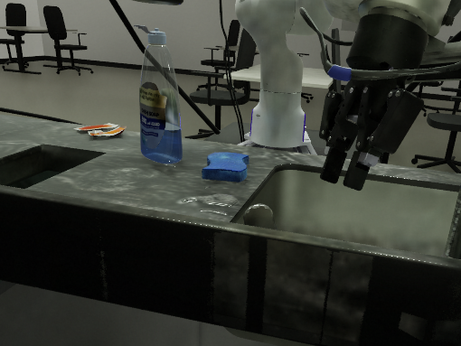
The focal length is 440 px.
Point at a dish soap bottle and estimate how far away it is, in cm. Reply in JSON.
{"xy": [167, 116], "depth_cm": 78.7}
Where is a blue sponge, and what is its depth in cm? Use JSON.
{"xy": [232, 166], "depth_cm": 77.5}
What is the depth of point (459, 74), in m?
0.474
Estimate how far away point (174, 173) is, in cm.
78.7
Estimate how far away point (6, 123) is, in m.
1.027
